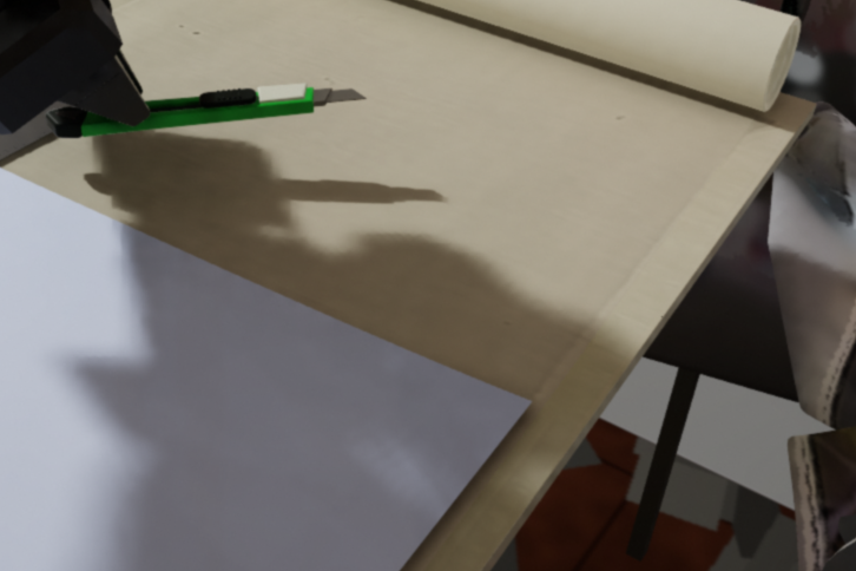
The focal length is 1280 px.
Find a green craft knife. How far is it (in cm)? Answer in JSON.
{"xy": [160, 113], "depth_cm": 61.8}
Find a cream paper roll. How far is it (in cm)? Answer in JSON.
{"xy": [716, 45], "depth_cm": 73.8}
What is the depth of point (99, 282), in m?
0.551
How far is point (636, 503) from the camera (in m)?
1.630
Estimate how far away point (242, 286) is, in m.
0.559
